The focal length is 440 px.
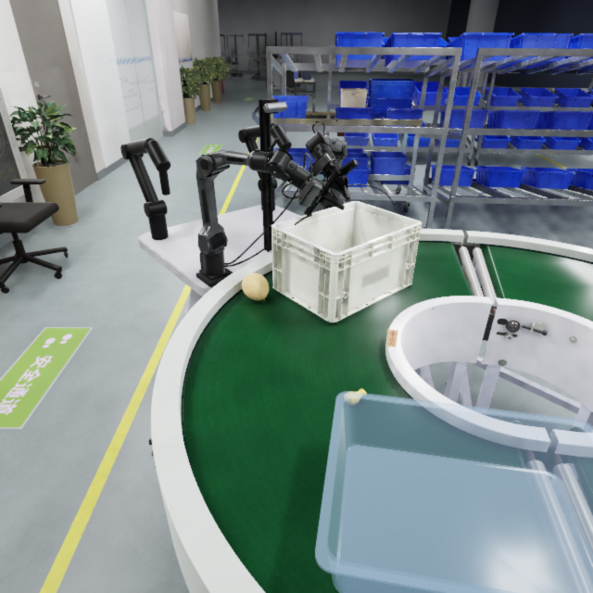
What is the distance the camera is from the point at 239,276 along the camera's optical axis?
148.6 centimetres

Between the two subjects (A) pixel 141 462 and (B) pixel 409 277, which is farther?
(A) pixel 141 462

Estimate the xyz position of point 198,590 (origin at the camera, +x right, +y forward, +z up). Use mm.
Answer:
(-156, 696, -469)

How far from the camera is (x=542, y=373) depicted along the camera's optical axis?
4.554 ft

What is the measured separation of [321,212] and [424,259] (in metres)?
0.490

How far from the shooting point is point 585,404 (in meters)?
1.291

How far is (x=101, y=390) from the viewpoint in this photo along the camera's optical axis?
222.4 cm

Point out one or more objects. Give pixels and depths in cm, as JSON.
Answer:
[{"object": "white tote box", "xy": [309, 265], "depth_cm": 130.5}, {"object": "tan plush toy", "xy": [258, 283], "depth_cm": 138.2}, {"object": "white round ring", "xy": [542, 352], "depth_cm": 136.2}]

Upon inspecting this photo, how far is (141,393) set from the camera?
2.207 meters

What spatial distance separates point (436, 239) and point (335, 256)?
832mm

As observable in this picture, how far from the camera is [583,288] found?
150.5 cm

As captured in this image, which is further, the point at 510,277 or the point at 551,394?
the point at 551,394

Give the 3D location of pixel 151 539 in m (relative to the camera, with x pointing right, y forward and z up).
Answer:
(-0.518, 1.558, -0.869)

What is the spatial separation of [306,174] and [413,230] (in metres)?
0.388

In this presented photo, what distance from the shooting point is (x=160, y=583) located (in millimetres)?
1433

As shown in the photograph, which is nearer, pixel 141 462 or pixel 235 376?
pixel 235 376

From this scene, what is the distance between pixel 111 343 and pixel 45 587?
1.365 meters

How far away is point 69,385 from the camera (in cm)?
225.2
